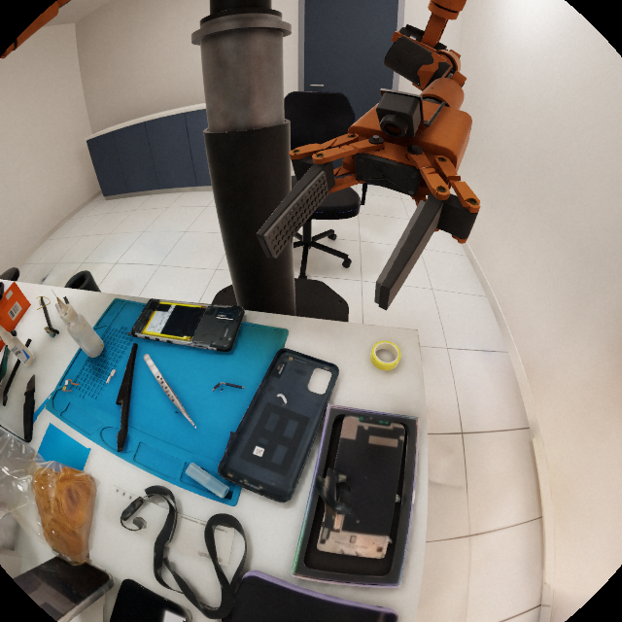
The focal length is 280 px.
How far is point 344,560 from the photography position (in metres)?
0.17

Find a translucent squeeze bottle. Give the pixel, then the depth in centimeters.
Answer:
(92, 342), 30.2 centimeters

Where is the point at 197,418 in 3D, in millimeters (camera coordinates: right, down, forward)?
(-125, 119, 273)

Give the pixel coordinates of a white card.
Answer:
(193, 531)

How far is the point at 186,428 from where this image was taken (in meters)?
0.26

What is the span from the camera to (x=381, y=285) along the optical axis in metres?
0.12

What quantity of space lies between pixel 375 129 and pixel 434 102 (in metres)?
0.09

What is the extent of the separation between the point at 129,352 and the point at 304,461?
10.87 inches

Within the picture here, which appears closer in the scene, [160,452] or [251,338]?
[160,452]

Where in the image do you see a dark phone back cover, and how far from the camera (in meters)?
(295, 431), 0.268 meters

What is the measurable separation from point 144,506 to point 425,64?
0.58 meters

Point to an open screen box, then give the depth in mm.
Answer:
(394, 565), 162 mm

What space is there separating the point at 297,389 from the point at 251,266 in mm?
330

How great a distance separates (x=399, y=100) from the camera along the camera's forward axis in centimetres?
12.8

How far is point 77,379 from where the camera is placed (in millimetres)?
289

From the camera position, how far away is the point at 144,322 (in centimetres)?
35.2

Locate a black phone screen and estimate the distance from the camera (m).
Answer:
(348, 514), 0.201 m

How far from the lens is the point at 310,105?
1280 mm

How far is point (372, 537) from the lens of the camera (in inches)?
7.28

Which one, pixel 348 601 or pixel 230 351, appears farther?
pixel 230 351

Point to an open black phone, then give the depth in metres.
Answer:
(159, 323), 0.352 metres

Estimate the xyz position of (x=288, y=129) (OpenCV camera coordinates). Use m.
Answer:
(-0.039, -0.312, 0.405)
